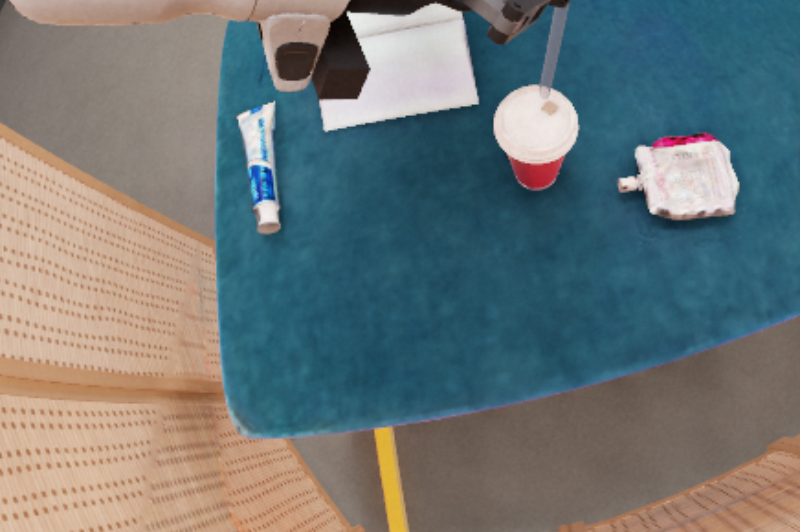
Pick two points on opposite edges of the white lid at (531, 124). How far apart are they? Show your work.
Real size ≈ 7.9 cm
Edge pixels: (493, 124), (577, 124)
Size in pixels = 577 - 493 = 84 px
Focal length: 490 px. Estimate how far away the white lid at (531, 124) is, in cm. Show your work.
Depth = focal length * real size / size in pixels = 490 * 7.9 / 84 = 46.1 cm
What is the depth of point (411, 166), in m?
0.593
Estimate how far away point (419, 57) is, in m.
0.624
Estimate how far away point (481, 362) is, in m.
0.499
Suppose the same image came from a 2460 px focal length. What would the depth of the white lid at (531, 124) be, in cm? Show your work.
Depth = focal length * real size / size in pixels = 2460 * 7.9 / 84 = 231.4 cm
